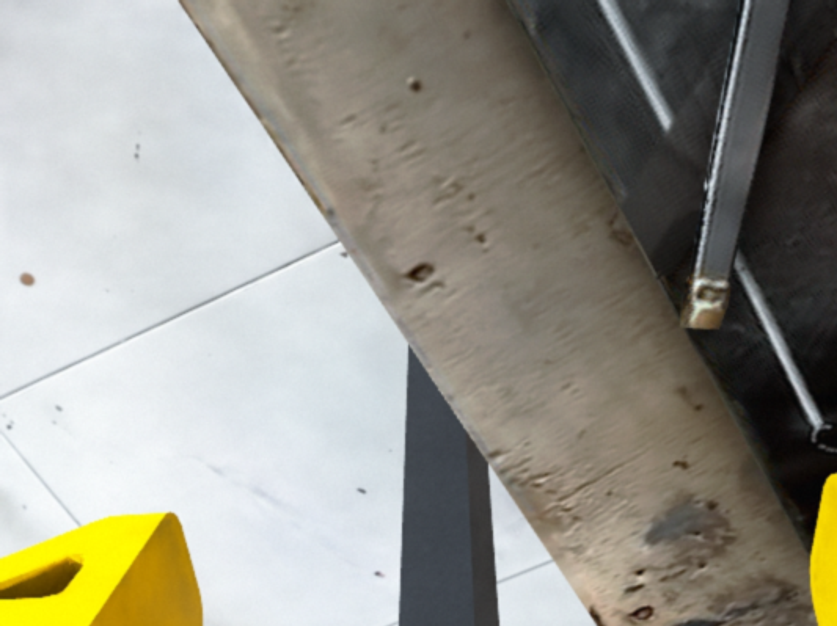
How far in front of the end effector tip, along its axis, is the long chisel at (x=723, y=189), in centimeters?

12.9 centimeters

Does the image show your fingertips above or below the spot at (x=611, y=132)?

below

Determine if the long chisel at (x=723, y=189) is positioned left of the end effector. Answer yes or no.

no

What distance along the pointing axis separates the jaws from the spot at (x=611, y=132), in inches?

5.2 inches

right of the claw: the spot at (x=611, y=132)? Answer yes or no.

yes

